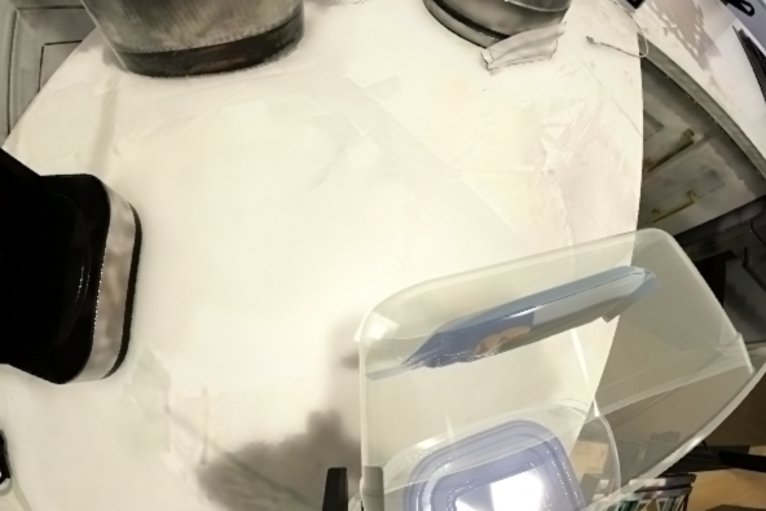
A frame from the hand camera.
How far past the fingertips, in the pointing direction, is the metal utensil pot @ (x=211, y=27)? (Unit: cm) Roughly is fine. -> approx. 17 cm
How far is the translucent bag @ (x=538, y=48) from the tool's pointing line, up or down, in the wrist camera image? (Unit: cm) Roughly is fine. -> 22 cm up
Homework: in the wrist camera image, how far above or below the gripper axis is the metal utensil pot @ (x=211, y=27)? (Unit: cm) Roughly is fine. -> 20 cm up
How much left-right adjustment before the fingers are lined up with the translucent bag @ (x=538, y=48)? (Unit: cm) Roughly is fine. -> 18 cm to the right
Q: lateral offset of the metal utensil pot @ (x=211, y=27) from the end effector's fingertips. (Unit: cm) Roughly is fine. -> 11 cm to the left
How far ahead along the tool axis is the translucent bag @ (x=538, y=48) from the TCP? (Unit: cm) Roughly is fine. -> approx. 25 cm
